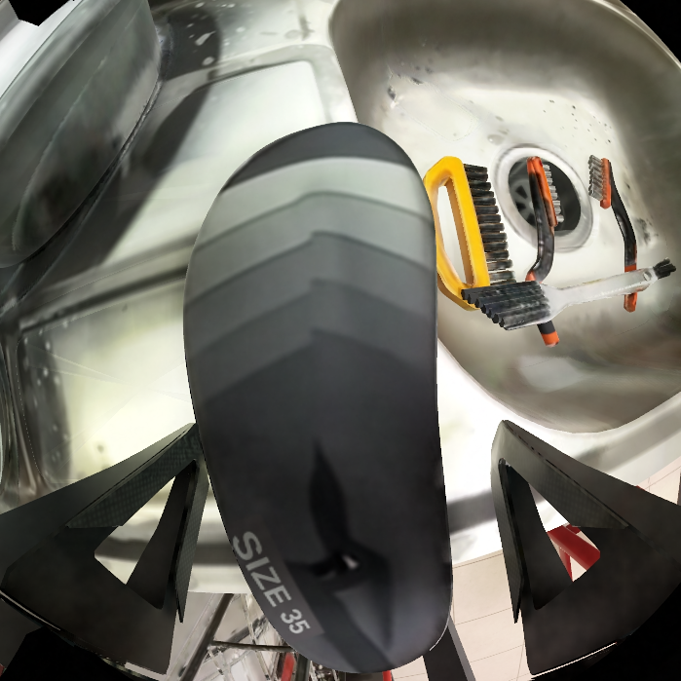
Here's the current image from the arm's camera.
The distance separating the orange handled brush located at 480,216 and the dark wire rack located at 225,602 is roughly 687 mm.
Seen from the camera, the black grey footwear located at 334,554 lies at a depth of 96 mm.
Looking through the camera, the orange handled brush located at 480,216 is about 220 mm away.
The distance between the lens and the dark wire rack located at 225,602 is 457 mm.
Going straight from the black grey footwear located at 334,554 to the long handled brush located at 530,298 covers 203 mm.
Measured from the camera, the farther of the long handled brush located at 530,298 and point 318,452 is the long handled brush located at 530,298.
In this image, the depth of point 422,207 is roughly 107 mm.
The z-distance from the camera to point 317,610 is 93 mm.
